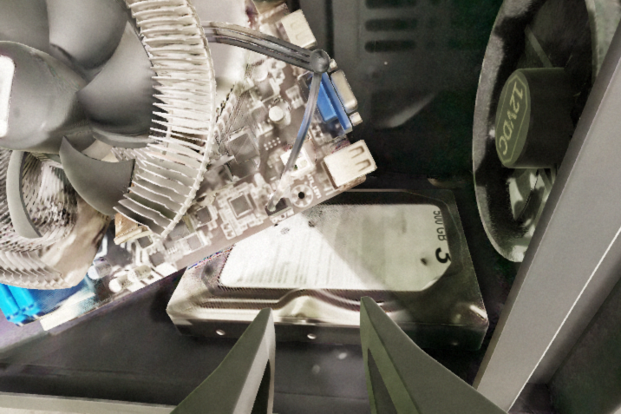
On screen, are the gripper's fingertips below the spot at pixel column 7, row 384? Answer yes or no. no
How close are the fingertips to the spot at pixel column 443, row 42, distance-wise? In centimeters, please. 18 cm
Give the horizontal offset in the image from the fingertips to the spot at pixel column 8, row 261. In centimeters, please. left: 10 cm
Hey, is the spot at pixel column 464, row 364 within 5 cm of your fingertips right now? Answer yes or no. no
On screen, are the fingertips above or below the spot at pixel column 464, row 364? above
